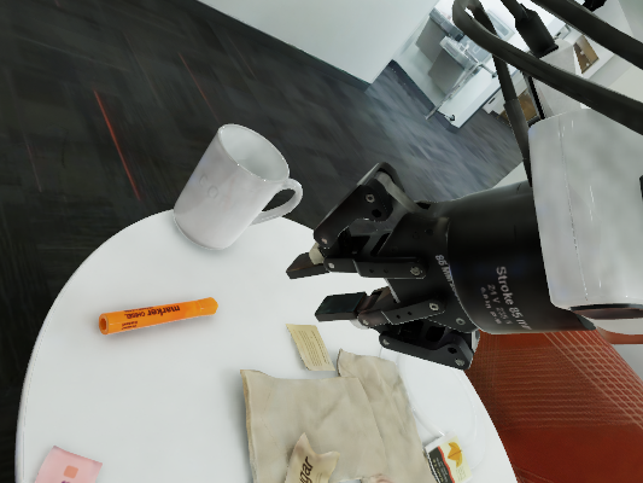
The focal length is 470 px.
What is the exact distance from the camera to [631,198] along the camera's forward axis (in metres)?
0.152

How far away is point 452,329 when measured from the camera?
11.43 inches

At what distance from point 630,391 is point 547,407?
174 mm

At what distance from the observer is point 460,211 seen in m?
0.235

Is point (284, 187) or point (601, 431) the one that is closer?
point (284, 187)

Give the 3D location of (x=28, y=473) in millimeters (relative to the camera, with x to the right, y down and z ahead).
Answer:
(-191, 151, 302)

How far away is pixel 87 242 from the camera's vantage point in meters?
1.395

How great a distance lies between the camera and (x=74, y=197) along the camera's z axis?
147.6 centimetres

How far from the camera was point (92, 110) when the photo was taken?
1823 mm

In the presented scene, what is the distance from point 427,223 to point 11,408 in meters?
1.093

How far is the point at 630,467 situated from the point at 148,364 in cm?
109.0

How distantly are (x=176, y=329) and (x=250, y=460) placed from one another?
0.453 feet

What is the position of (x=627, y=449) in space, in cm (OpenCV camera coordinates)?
(65.8, 44.7, 103.3)

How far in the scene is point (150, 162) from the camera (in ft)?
6.030

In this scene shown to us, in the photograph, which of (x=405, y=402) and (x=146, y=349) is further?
(x=405, y=402)

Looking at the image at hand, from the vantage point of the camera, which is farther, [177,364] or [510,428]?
[510,428]

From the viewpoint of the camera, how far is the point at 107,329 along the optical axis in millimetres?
389

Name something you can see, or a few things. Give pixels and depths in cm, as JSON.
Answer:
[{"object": "white cup", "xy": [221, 216], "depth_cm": 50.9}, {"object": "orange marker", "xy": [181, 310], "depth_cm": 44.5}, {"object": "beige sugar packet", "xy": [308, 336], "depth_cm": 55.4}]
